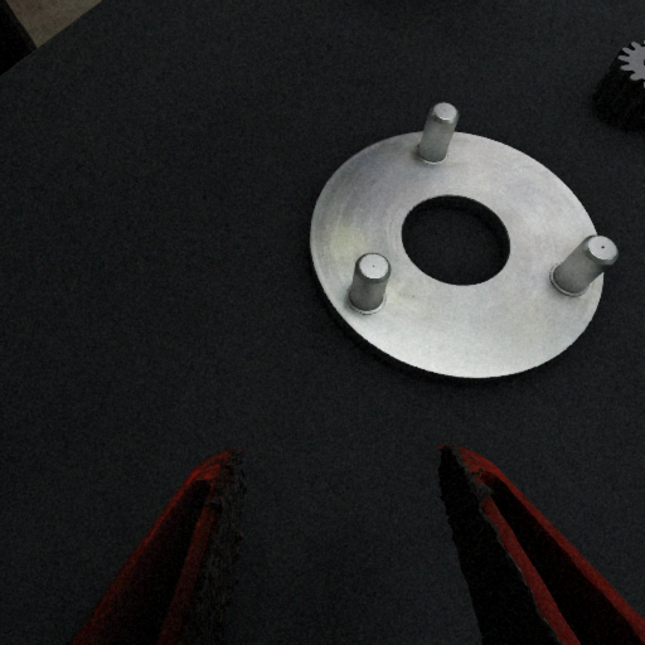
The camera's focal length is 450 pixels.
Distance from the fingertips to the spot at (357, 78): 250 mm.
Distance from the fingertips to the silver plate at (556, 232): 178 mm.
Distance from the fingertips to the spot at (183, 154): 206 mm.
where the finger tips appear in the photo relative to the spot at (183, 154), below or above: Below.
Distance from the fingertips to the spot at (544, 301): 146 mm.
